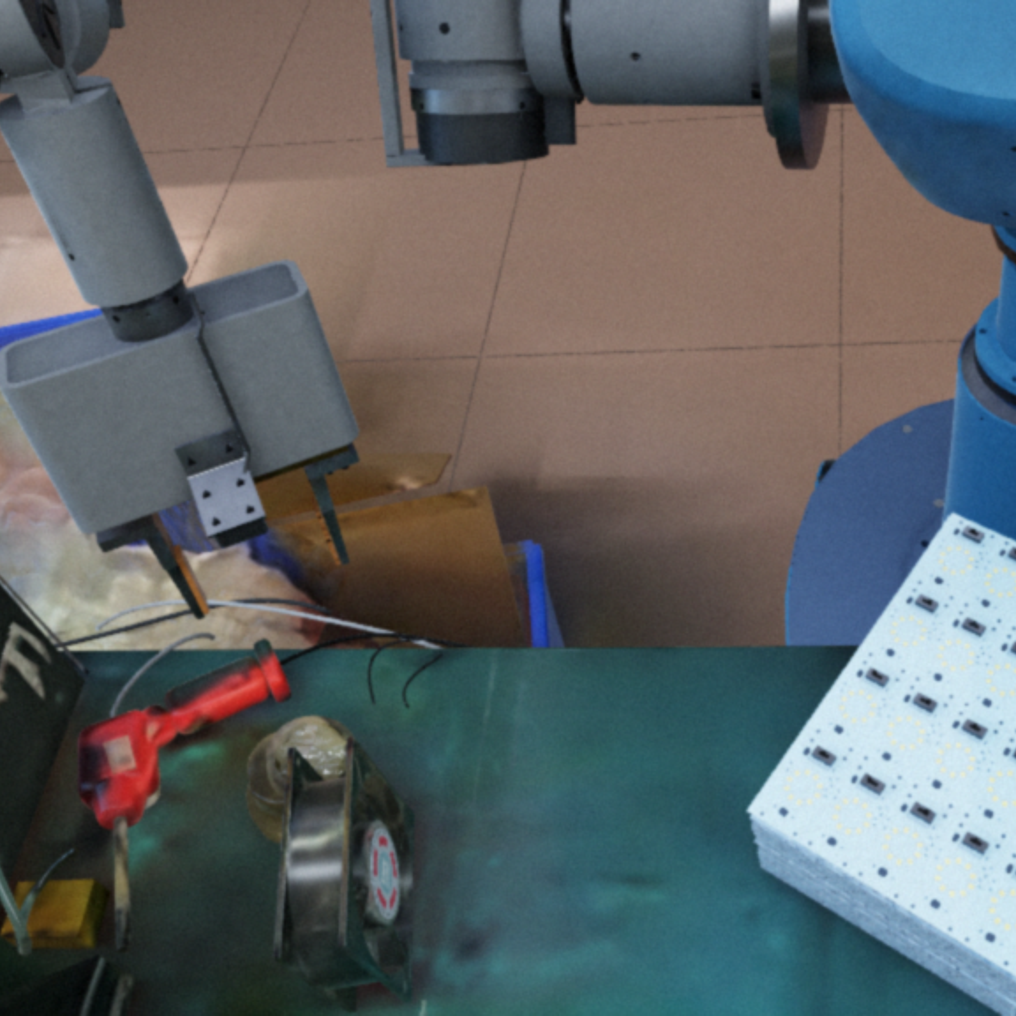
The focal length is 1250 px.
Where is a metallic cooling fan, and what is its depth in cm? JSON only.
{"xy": [343, 898], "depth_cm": 66.7}
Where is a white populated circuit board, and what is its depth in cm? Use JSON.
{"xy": [999, 784], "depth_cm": 69.4}
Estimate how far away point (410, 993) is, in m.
0.75
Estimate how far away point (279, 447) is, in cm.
60.2
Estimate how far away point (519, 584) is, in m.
1.50
